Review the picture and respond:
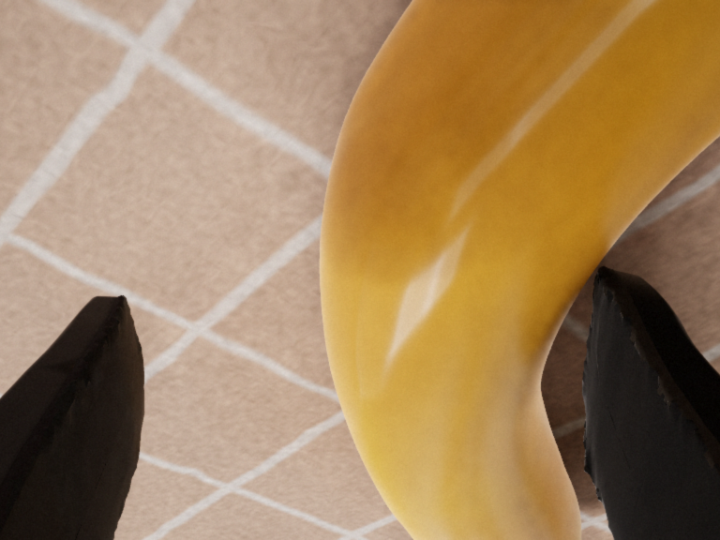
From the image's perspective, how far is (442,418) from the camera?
0.118 meters

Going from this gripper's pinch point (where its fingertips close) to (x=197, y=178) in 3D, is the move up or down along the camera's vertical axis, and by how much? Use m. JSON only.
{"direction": "up", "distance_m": 0.027}

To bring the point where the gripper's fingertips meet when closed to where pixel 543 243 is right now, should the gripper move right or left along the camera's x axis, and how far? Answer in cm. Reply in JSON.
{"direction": "right", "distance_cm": 1.9}

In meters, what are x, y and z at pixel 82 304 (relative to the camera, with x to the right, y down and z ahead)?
(-0.051, 0.006, 0.160)

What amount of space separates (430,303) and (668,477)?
0.104 ft

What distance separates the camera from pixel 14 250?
0.150m

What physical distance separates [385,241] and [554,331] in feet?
0.084

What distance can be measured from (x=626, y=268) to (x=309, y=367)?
64 mm

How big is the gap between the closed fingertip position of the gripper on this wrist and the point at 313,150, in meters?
0.034

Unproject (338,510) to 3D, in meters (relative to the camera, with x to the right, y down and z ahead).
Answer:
(-0.005, 0.060, 0.218)

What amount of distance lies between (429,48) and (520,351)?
0.039 m

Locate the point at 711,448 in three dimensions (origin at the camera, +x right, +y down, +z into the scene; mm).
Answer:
(33, 17, 82)

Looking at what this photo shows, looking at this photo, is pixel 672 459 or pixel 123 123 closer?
pixel 672 459

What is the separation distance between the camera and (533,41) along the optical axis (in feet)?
0.273

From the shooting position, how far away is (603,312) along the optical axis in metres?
0.108

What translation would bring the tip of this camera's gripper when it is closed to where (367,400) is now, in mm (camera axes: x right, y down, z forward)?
(0, 6, 2)

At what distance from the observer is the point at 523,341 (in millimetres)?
106

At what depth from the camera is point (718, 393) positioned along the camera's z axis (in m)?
0.091

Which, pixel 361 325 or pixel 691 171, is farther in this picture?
pixel 691 171

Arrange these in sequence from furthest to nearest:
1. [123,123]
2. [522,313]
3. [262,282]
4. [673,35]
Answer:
[262,282], [123,123], [522,313], [673,35]

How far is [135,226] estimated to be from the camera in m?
0.145

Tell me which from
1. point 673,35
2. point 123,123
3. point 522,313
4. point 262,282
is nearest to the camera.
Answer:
point 673,35

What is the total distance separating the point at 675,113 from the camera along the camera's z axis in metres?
0.084

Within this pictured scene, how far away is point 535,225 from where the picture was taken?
91mm

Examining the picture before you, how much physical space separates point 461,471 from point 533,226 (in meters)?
0.052

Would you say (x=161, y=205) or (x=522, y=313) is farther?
(x=161, y=205)

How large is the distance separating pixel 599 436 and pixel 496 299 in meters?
0.027
